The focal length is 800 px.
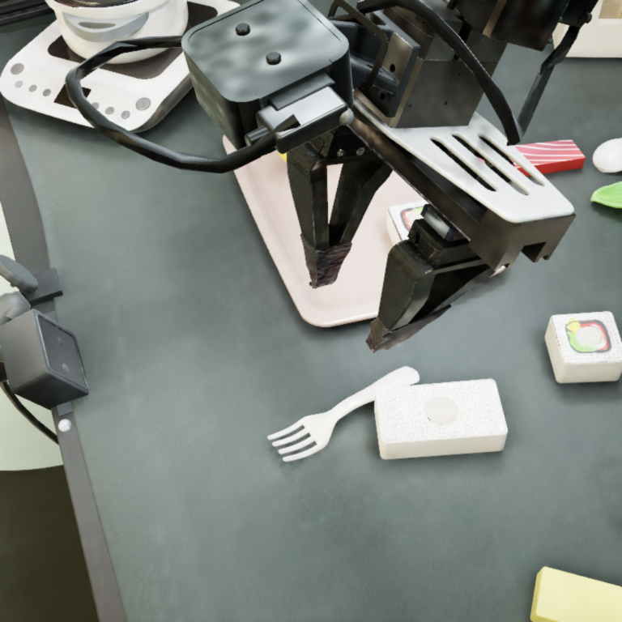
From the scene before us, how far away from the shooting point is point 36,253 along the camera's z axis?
581mm

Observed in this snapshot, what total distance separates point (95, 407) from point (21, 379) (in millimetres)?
50

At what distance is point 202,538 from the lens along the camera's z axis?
43.8 cm

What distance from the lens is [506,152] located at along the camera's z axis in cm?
33.4

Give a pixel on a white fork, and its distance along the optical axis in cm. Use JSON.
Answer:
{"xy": [406, 374], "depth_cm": 49.2}

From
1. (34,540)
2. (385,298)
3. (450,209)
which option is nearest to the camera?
(450,209)

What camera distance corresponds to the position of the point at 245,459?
467 millimetres

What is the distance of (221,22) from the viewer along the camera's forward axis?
0.918 ft

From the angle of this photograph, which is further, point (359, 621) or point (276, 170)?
point (276, 170)

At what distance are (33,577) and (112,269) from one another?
27.9 cm

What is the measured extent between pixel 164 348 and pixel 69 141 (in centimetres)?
23.8

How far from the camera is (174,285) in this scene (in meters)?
0.554

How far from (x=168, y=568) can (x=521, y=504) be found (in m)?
0.196

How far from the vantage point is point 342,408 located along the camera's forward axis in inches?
18.62

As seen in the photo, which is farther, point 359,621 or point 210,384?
point 210,384

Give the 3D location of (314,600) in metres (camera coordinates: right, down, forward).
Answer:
(0.002, 0.150, 0.414)

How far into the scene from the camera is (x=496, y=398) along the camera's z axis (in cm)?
45.9

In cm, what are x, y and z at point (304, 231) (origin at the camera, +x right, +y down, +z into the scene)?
(-0.3, -4.0, 40.2)
